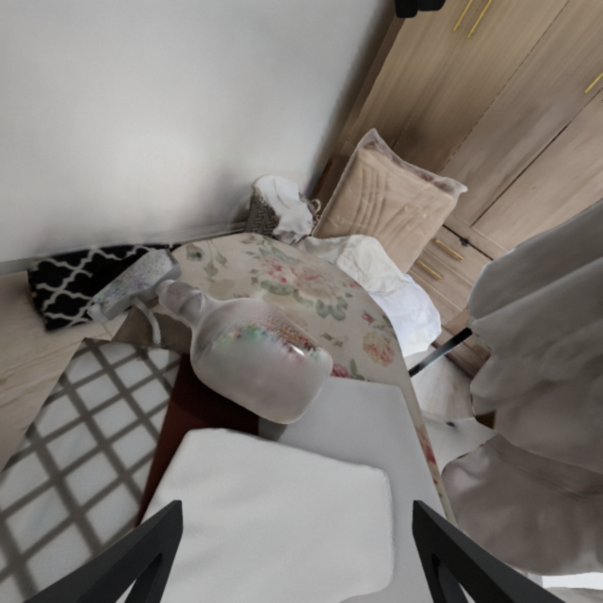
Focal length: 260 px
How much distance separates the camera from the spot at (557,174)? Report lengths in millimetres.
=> about 1322 millimeters
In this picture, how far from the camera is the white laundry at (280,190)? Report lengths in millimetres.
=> about 1603 millimeters
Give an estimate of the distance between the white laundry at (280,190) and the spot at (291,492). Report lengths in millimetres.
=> about 1637 millimeters
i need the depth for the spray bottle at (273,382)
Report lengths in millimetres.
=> about 202 millimeters
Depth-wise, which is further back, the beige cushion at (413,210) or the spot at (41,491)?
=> the beige cushion at (413,210)
